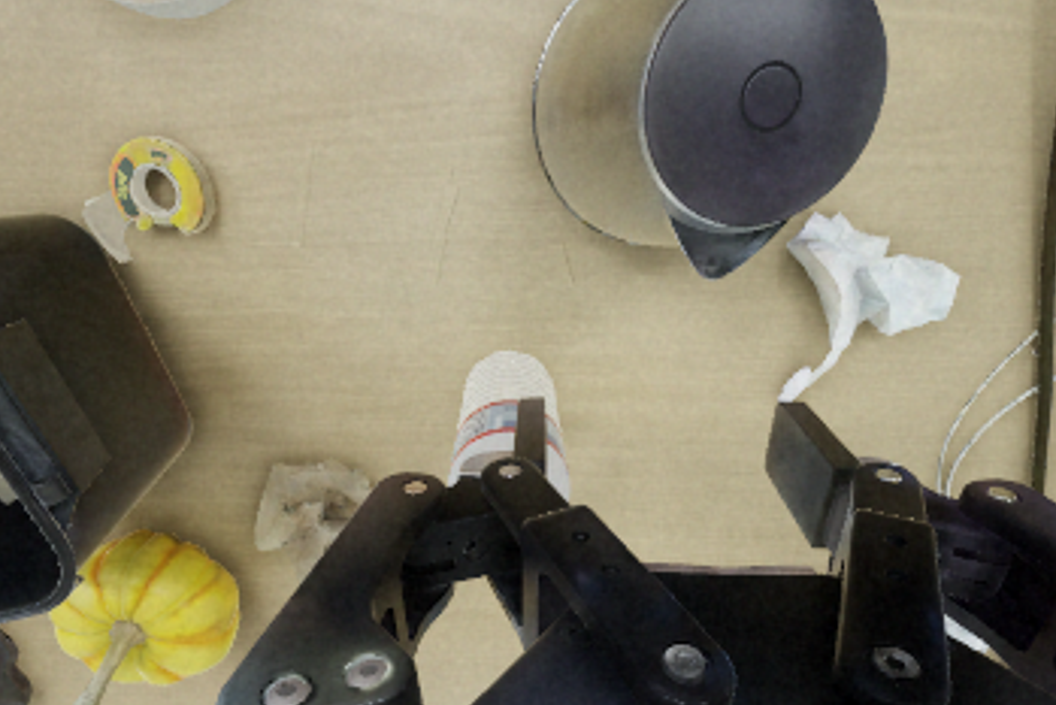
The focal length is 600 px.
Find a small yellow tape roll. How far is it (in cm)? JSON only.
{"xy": [177, 158], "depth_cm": 34.8}
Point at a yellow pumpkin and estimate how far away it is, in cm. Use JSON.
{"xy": [131, 621], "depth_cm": 44.5}
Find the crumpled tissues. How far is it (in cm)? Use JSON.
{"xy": [918, 285], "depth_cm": 37.1}
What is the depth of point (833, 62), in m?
0.188
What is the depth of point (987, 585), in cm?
11.7
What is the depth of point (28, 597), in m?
0.312
